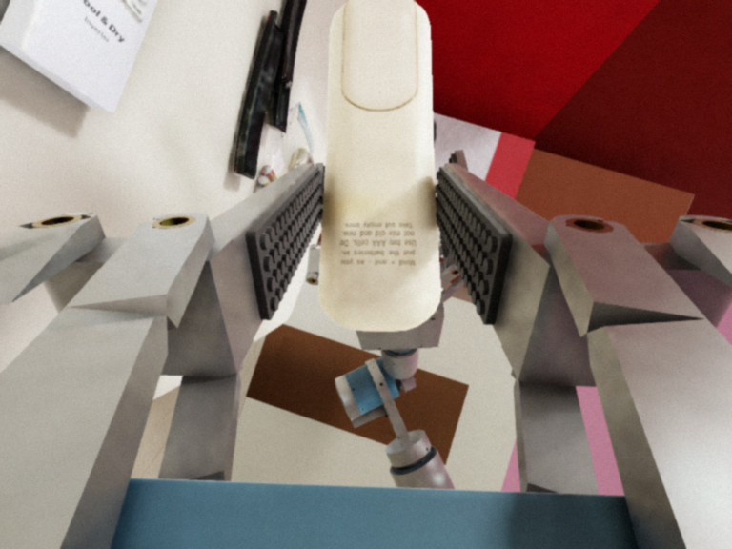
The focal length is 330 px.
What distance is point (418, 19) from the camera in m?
0.137

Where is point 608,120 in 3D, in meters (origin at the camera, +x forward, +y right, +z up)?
(0.979, 0.711, 0.451)

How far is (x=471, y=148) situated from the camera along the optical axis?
3.178 ft

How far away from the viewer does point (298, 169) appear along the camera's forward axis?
116mm

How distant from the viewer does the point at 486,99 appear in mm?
1050

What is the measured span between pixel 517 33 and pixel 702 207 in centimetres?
103.2

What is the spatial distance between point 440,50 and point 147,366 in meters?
1.120

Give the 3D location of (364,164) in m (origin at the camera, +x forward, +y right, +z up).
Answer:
(0.125, -0.001, 0.041)

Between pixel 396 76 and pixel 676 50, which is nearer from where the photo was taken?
pixel 396 76

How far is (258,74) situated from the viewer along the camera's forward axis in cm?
32.5

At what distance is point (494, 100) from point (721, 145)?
0.633 metres

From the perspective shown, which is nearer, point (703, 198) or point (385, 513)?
point (385, 513)

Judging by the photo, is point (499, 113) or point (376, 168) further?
point (499, 113)

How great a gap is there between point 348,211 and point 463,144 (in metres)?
0.963

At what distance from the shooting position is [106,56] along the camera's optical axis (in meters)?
0.170

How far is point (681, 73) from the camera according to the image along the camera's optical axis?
77.8cm

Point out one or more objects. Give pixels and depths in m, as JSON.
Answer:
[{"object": "black remote cover", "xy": [250, 151], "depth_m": 0.366}, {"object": "cream remote control", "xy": [389, 153], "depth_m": 0.125}, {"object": "cream battery cover", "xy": [371, 31], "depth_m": 0.134}]

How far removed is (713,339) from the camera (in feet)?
0.083
